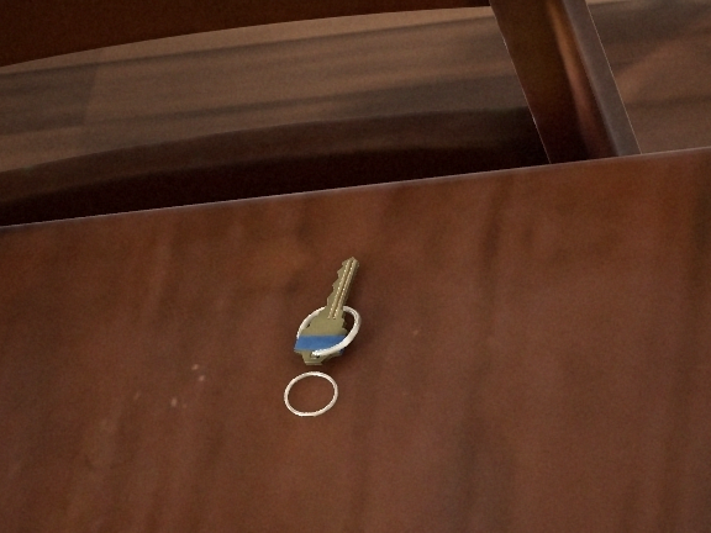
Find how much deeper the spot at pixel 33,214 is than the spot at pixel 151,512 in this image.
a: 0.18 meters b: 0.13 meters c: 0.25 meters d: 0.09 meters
a
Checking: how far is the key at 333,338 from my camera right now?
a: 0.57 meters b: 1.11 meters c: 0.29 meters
b
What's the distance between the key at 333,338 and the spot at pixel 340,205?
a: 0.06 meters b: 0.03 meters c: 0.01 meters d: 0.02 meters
a
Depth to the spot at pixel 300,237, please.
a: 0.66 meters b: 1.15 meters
b
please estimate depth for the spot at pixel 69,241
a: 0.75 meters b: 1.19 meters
b
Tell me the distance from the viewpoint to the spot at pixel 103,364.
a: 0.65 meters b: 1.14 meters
b
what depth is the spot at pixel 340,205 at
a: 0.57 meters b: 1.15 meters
b
